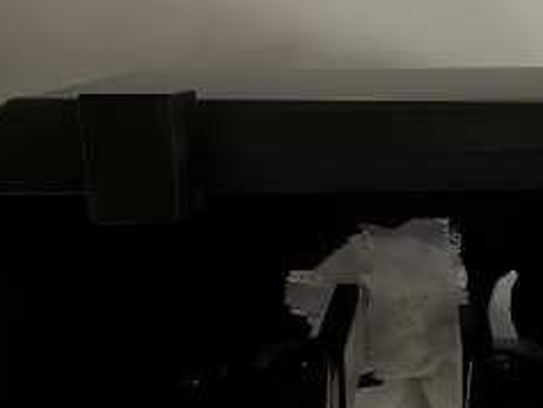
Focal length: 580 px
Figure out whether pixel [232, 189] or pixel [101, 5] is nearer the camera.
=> pixel [232, 189]
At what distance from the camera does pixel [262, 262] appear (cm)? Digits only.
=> 26
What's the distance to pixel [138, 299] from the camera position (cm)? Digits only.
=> 21
